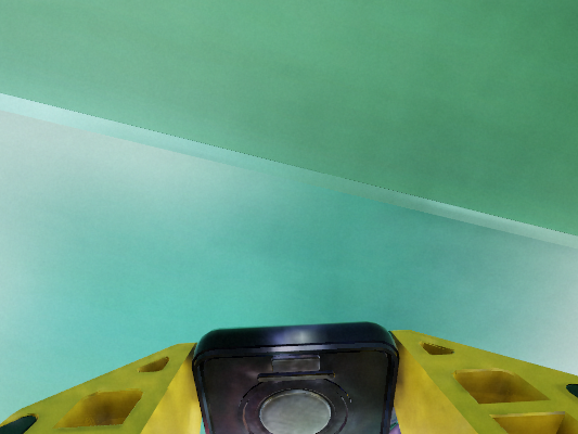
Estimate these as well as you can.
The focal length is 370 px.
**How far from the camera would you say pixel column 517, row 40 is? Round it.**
It's roughly 5 in from the lens.

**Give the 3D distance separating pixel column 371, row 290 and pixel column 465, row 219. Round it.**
Close to 2 in.

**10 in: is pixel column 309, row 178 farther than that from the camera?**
No

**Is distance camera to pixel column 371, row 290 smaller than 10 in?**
Yes

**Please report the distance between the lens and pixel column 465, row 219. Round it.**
It's about 6 in away.

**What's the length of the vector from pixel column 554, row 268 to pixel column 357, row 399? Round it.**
6 in or so.

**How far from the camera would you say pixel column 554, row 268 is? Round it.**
Depth: 7 in.

